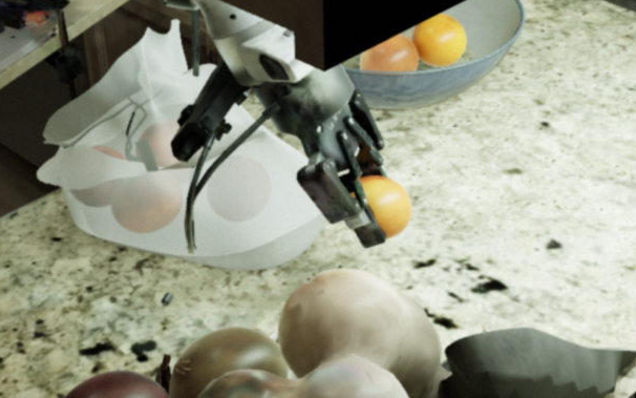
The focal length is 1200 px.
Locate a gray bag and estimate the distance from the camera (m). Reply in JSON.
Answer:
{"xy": [528, 369], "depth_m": 0.755}

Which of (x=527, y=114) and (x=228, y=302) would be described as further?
(x=527, y=114)

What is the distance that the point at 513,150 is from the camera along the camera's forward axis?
1.298 m

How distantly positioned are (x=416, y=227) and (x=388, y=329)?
0.382 meters

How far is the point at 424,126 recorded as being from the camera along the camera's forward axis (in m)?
1.343

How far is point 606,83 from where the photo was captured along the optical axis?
141.5 cm

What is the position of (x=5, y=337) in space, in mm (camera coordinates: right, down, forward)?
(-277, 123, 1056)

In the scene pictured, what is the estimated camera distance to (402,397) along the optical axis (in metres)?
0.761

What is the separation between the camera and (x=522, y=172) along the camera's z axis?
4.139ft

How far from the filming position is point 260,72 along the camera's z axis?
37.52 inches

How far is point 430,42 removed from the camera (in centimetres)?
137.4

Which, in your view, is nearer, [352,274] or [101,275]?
[352,274]

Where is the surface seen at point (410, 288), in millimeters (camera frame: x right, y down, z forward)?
(85, 82, 1105)

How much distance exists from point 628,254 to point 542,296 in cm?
10.8

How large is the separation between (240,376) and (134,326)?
32.5 cm

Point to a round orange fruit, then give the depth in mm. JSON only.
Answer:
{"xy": [390, 211], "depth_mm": 1032}

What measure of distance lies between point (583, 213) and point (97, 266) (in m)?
0.478

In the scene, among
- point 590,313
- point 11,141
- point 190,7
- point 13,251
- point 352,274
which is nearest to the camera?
point 352,274

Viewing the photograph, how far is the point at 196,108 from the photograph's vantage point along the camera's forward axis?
0.986 m
